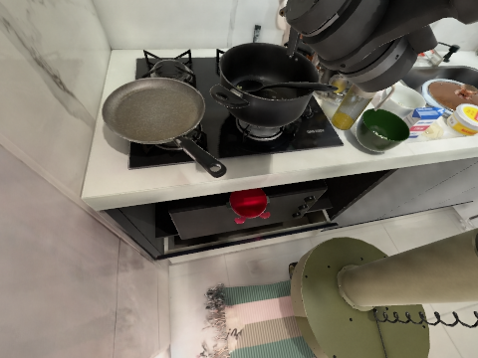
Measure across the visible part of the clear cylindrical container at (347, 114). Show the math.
True size: about 10.4 cm
Opposite edges: (338, 129), (359, 96)
Size in pixels = sqrt((359 - 338)^2 + (129 - 96)^2) = 39 px
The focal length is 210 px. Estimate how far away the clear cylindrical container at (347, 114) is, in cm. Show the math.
Depth = focal length * true size / size in pixels = 210 * 10.4 / 39 = 56.0 cm
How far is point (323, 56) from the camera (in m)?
0.214
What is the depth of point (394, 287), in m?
0.681
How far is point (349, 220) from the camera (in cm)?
111.9
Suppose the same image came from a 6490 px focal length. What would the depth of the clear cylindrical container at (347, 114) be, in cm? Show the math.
Depth = focal length * true size / size in pixels = 6490 * 10.4 / 39 = 1730.7 cm
